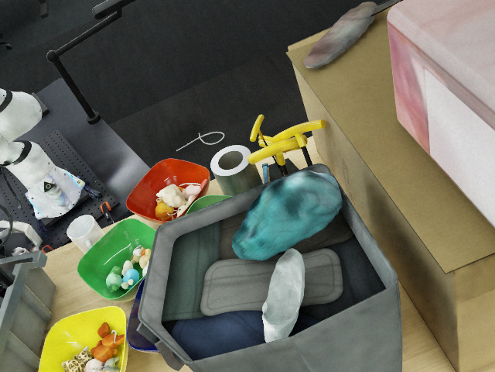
### Tell me the width of the teal cloth at 278,231 in the real world. Use millimeters.
106 millimeters

### Can you see whether the teal cloth at 278,231 or the rust plush elephant at 110,341 is farther from the camera?
the rust plush elephant

### How long is the teal cloth at 278,231, measured along its longest visible side, in millimeters?
199 millimeters

